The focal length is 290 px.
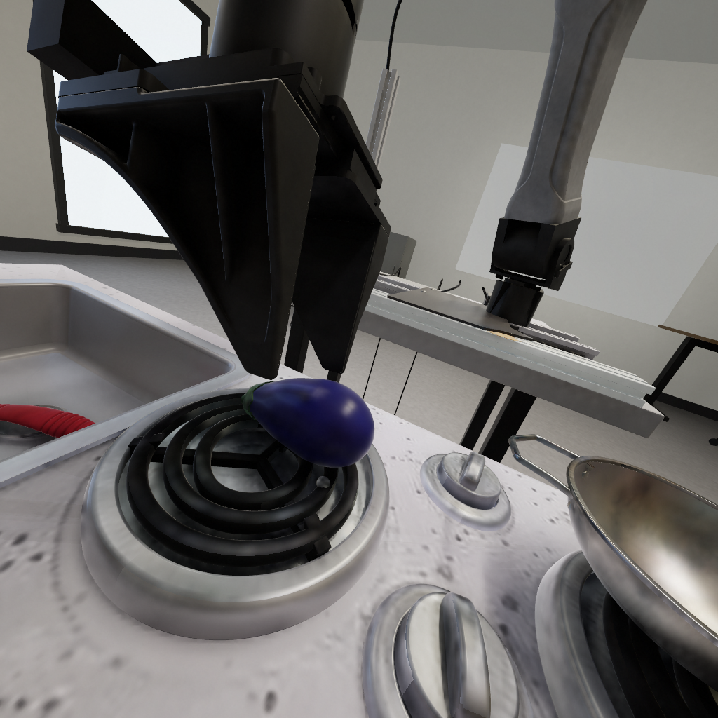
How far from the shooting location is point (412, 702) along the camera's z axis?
8.4 centimetres

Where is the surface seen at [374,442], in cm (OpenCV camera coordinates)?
(1.0, 5.7, 19.9)

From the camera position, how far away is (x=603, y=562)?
0.325ft

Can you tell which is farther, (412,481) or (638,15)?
(638,15)

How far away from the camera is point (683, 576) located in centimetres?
12.7

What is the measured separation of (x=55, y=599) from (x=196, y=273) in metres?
0.109

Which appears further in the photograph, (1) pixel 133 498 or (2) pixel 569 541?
(2) pixel 569 541

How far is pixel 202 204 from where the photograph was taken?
10.4 centimetres

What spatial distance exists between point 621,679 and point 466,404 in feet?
5.839

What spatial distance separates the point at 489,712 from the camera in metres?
0.077

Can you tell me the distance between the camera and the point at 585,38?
9.79 inches

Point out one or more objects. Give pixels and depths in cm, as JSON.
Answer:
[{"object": "purple eggplant", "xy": [332, 423], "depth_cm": 12.0}, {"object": "silver metal bowl", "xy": [615, 518], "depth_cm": 14.2}, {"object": "stove knob", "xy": [463, 475], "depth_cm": 16.5}]

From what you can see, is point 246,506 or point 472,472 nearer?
point 246,506

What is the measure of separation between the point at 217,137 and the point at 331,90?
0.230 ft

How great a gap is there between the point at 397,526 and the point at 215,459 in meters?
0.093

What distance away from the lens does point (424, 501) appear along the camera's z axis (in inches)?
6.39

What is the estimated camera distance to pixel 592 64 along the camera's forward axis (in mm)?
253

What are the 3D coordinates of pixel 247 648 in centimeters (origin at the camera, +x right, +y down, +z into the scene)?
(-3.4, 8.9, 9.0)
